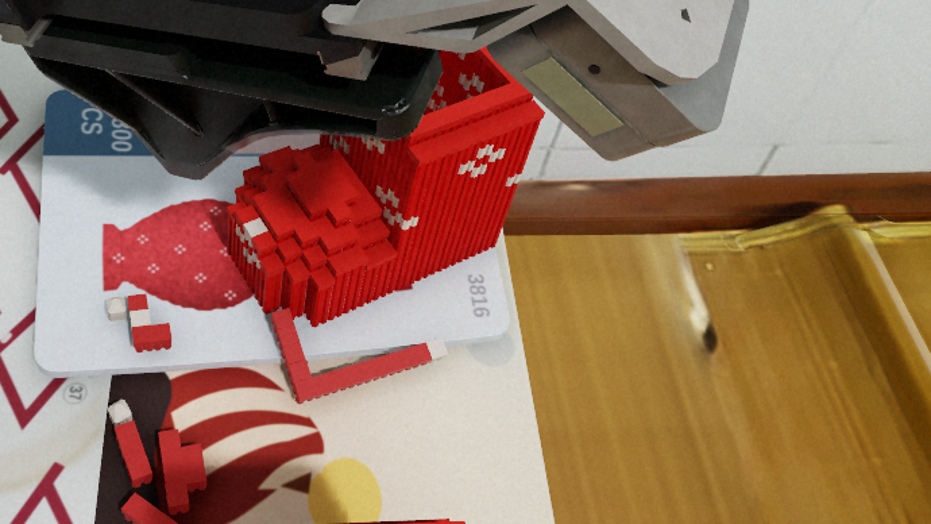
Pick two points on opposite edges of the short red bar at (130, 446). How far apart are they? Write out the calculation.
Real span ≈ 2.2 cm
Endpoints: (123, 424), (143, 481)
Span in the image = √((143 − 123)² + (481 − 424)²) = 60 px
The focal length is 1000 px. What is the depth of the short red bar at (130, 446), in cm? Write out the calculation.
Distance = focal length × real span / span in the image = 1000 × 2.2 / 60 = 36.7 cm
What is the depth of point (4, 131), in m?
0.44
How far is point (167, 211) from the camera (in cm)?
42.1
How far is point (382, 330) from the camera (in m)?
0.39
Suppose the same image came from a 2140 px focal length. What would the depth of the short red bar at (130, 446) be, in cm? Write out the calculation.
Distance = focal length × real span / span in the image = 2140 × 2.2 / 60 = 78.5 cm
